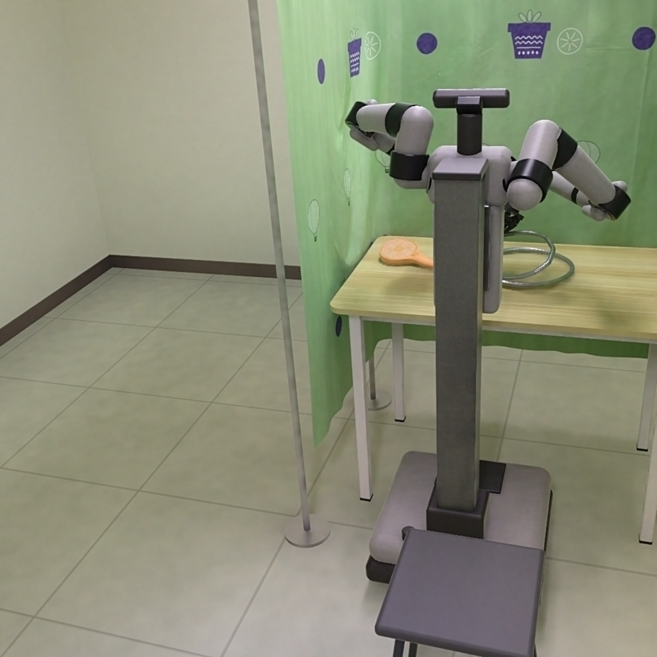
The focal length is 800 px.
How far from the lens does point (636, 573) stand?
2323 mm

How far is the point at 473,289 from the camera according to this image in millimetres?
1875

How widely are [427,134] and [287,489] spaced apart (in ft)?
4.597

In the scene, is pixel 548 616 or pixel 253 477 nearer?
pixel 548 616

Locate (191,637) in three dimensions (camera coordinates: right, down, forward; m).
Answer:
(-0.382, 0.862, 2.223)

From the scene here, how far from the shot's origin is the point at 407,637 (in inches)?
63.88

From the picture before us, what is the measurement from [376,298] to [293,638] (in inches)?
39.18

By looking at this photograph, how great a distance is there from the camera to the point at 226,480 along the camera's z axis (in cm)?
285.1

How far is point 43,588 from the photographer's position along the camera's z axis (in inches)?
95.87

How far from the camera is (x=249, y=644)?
2.187m

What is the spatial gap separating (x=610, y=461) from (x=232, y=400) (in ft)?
4.932

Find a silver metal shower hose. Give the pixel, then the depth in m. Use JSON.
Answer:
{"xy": [541, 267], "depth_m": 2.318}

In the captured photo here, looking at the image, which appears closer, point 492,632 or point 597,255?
point 492,632

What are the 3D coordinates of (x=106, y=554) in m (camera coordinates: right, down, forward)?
(-0.712, 0.722, 2.552)

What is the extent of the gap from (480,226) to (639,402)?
1.631 metres

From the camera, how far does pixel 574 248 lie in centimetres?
262.9

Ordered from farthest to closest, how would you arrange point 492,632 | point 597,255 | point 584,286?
point 597,255
point 584,286
point 492,632

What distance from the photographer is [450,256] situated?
6.087 ft
